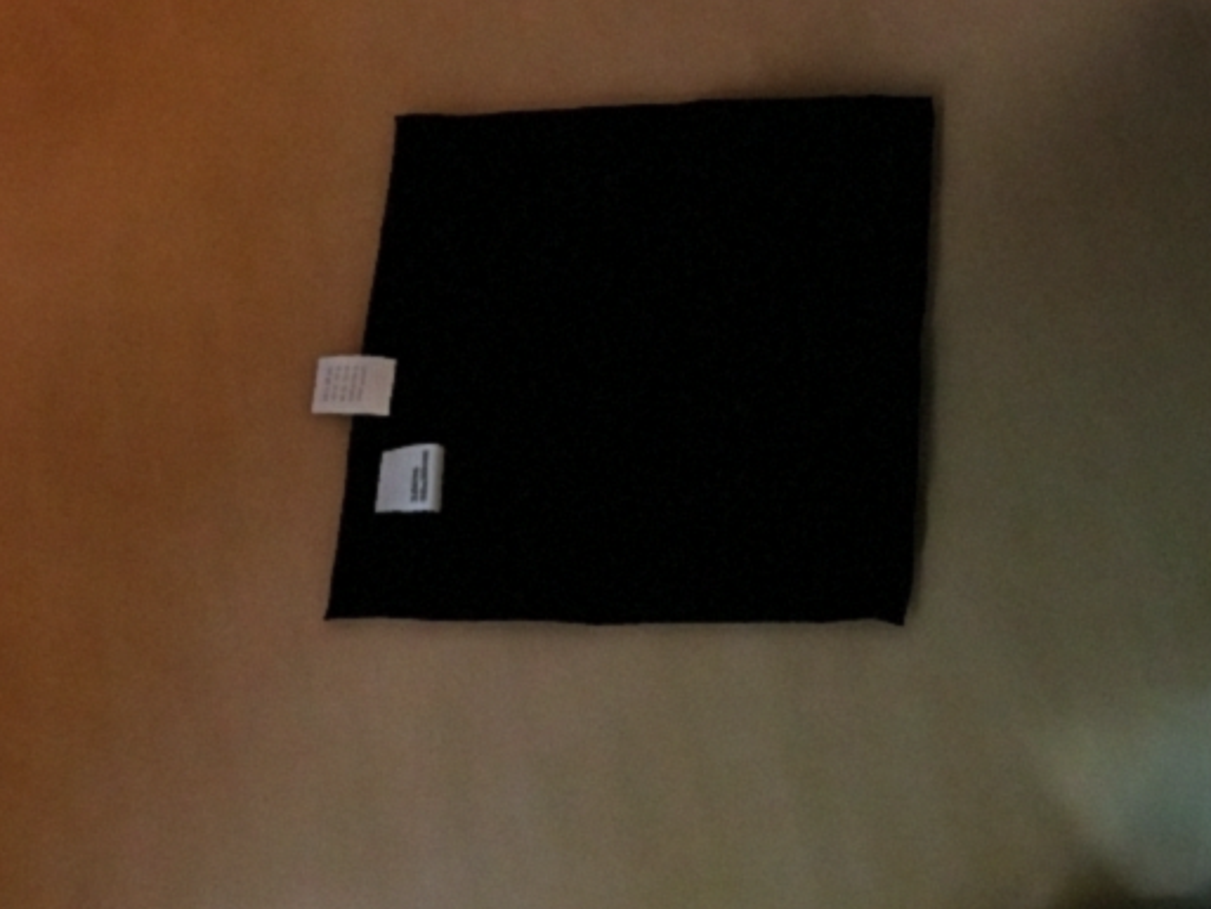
Q1. How broad is the black towel at (534, 331), in m?
A1. 0.338

Q2. What's the range from the camera to the black towel at (534, 331), in m?
A2. 1.058

